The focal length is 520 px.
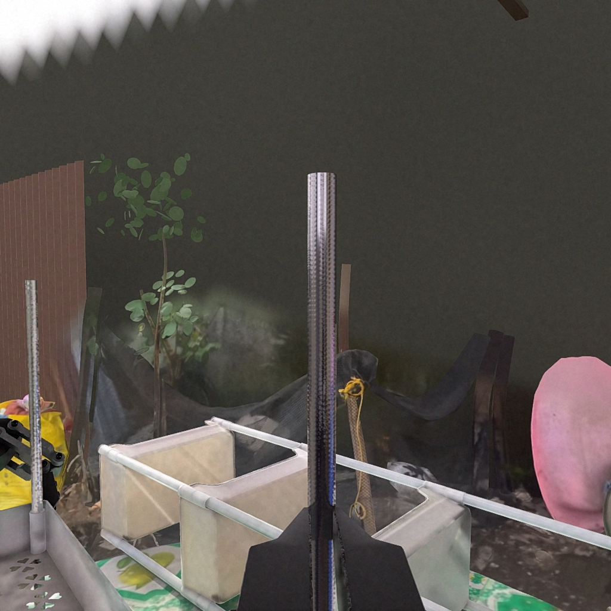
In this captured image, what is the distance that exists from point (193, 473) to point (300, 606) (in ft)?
2.745

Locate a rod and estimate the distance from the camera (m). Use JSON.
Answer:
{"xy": [320, 452], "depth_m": 0.133}

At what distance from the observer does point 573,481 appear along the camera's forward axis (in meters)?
1.762

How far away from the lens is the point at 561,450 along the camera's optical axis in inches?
70.40

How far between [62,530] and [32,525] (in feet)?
0.139

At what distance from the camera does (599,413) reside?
1746 mm

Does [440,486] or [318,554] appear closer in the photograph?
[318,554]

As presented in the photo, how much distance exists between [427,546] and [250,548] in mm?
518

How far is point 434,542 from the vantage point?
1.861 ft

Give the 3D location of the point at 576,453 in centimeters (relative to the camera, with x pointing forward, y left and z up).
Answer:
(175.9, -92.0, -50.3)

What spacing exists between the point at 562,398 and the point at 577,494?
1.059 ft

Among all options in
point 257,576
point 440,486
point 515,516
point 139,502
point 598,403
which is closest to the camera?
point 257,576

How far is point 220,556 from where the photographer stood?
63.0 centimetres

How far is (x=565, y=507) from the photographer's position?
1.785 meters

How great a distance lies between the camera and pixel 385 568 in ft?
0.318

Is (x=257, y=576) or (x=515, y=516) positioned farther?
(x=515, y=516)

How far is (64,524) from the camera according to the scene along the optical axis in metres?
0.361

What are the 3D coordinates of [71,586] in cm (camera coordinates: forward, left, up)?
(34.3, 15.5, -18.6)
